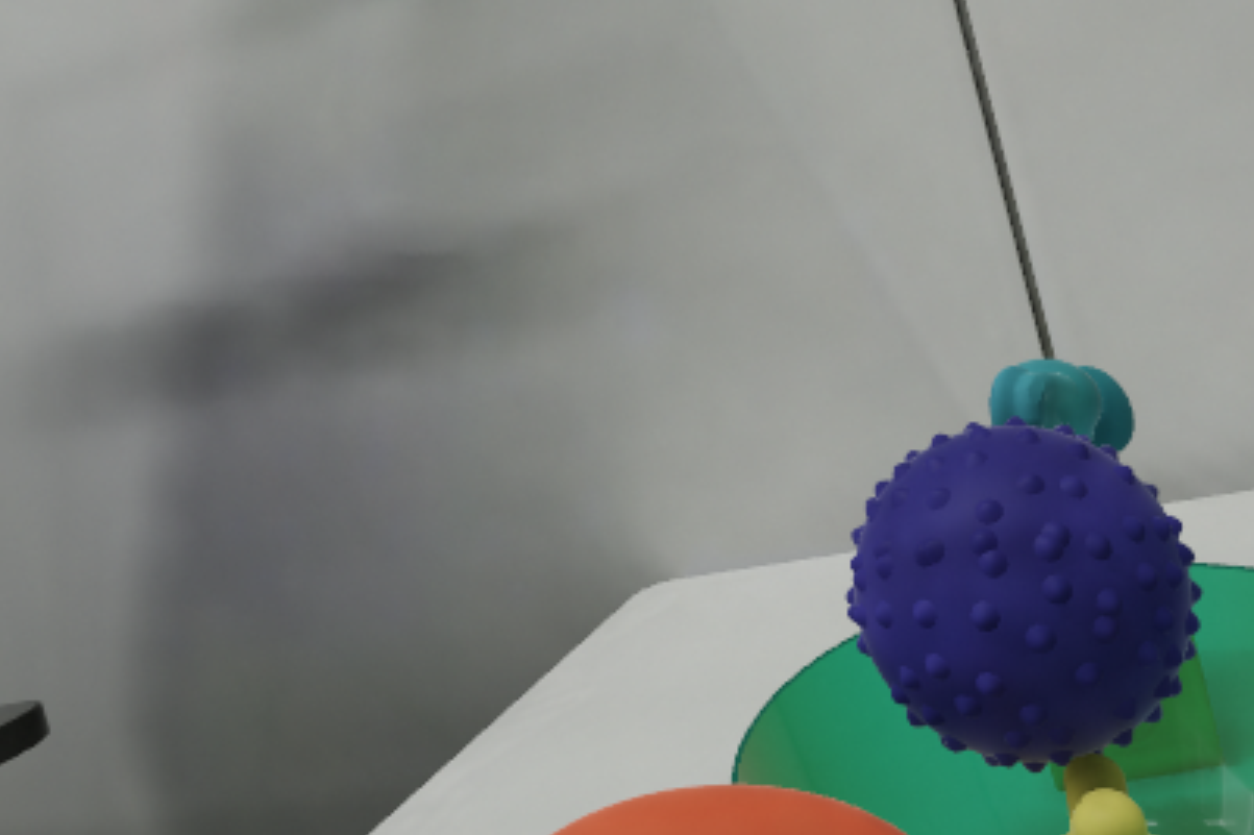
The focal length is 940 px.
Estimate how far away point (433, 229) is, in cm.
70.6
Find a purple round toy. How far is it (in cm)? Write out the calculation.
Pixel: (989, 526)
Opposite edges: (925, 449), (1128, 744)
Size in pixels = √((1128 − 925)² + (744 − 449)²) = 358 px
Actual size ≈ 8.0 cm
Depth = focal length × actual size / size in pixels = 940 × 8.0 / 358 = 21.0 cm
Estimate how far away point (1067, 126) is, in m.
0.557
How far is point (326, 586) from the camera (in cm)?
78.7
